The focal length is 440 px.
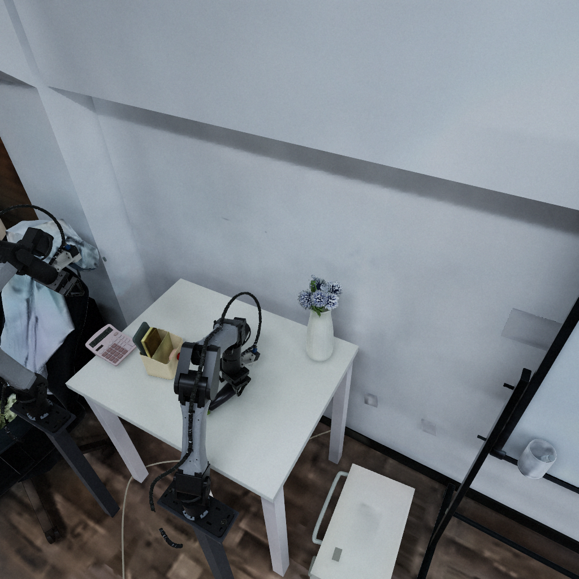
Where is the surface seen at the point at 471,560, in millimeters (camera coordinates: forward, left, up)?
(1758, -722, -1073)

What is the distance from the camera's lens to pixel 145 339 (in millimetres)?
1420

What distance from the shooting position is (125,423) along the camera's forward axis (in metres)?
2.250

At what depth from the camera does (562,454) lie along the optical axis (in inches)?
42.55

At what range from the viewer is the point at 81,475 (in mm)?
1643

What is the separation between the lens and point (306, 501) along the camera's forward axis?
6.368ft

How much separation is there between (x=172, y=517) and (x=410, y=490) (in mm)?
1007

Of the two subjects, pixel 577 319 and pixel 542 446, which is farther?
pixel 542 446

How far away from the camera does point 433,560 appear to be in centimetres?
176.2

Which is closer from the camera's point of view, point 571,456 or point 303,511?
point 571,456

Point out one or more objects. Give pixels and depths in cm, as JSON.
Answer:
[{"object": "brown rectangular block", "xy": [151, 342], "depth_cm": 143.6}, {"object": "pink calculator", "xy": [105, 348], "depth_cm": 157.3}]

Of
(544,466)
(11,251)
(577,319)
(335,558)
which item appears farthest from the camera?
(335,558)

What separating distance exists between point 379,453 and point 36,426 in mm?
1450

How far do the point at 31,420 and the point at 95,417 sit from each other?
93.9 cm

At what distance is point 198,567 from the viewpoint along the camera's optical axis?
1763mm

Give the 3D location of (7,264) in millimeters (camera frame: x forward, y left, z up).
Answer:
(1152, 733, 64)

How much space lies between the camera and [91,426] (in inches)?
88.28

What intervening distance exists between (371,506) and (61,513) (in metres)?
1.334
